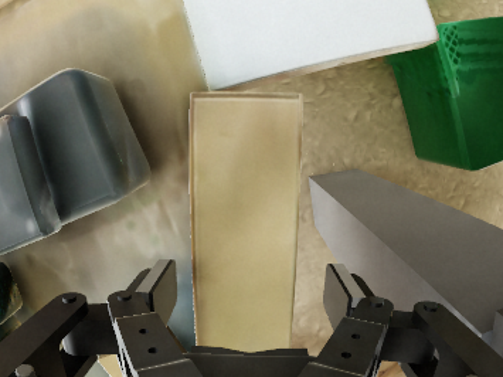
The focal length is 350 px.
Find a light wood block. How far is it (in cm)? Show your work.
Location: (262, 203)
Opposite edges: (189, 221), (298, 221)
Size in pixels = 298 - 189 = 109 px
Physical size: about 4.7 cm
Depth = focal length * physical size / size in pixels = 350 * 4.7 / 109 = 15.1 cm
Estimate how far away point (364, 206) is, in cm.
53.9
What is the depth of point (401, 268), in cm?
32.1
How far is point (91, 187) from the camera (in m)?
0.12
